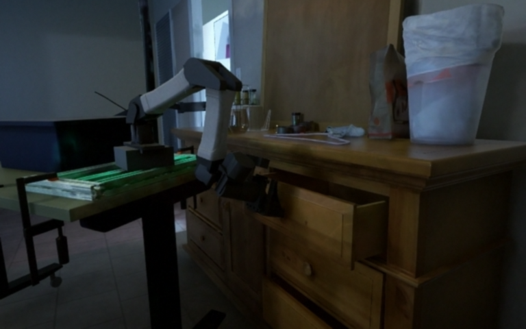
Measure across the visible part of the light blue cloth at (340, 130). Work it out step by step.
Actual span ≈ 14.8 cm
Edges: (325, 131), (364, 129)
Span in pixels = √((364 - 325)² + (131 - 129)²) = 39 px
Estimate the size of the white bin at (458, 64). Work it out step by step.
Actual span ≈ 32.7 cm
Edges: (453, 9), (453, 145)
Span in pixels = 145 - 9 = 136 px
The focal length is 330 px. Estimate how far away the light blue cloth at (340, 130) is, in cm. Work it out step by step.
Depth = focal length · actual span / span in pixels = 330 · 14.8 / 39 = 125.2 cm
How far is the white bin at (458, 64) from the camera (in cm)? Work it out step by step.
Depth = focal length · actual span / span in pixels = 330 · 32.7 / 136 = 79.3 cm
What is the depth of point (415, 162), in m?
0.650
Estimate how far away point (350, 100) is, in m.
1.307
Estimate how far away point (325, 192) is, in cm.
135.1
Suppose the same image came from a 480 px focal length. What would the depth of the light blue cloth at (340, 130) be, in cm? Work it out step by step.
Depth = focal length · actual span / span in pixels = 480 · 14.8 / 39 = 182.2 cm
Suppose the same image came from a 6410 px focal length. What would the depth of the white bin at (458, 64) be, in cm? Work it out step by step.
Depth = focal length · actual span / span in pixels = 6410 · 32.7 / 136 = 1541.2 cm
